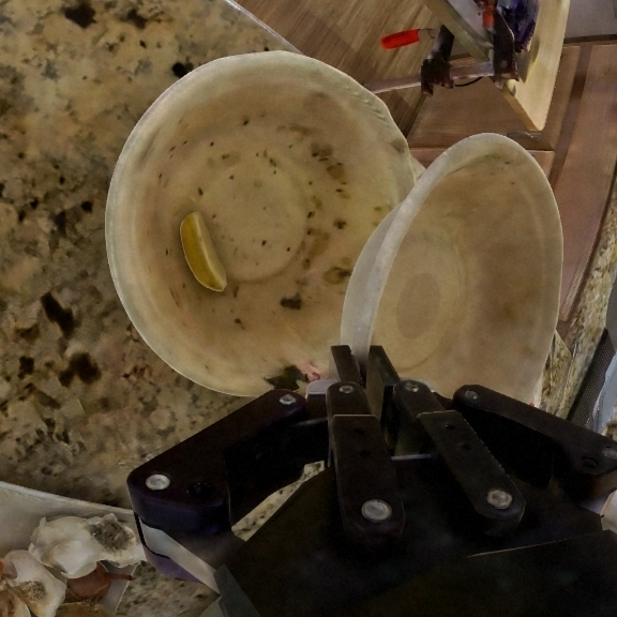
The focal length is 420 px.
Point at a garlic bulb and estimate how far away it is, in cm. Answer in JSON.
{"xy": [29, 581], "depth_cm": 22.7}
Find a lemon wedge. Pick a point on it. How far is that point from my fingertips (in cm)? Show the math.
Where the fingertips would meet: at (354, 368), depth ≈ 17.1 cm
Lemon wedge: at (211, 277), depth ≈ 26.5 cm
Ahead = object depth − fingertip depth = 26.5 − 17.1 = 9.4 cm
Right of the fingertips ≈ -7.4 cm
Down from the fingertips ≈ -4.4 cm
Total distance = √(ahead² + right² + down²) = √(9.4² + (-7.4)² + (-4.4)²) = 12.7 cm
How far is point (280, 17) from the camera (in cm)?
111.4
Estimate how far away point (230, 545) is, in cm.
7.6
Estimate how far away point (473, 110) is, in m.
1.115
